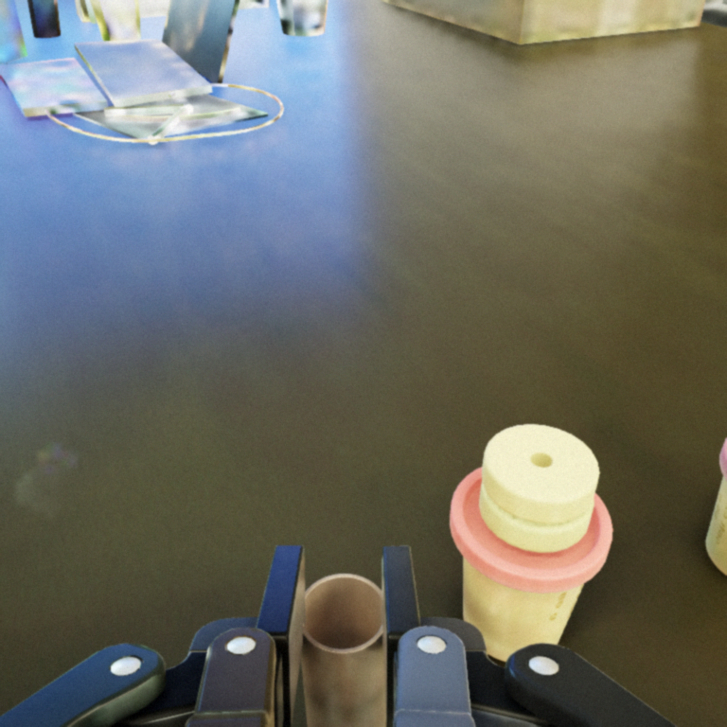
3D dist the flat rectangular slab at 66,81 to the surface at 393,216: 21.4 inches
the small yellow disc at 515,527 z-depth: 8.9 inches
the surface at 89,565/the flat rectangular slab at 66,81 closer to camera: the surface at 89,565
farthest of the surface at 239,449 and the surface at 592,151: the surface at 592,151
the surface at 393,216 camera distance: 23.2 inches
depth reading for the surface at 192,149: 28.5 inches
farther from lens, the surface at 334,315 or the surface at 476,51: the surface at 476,51
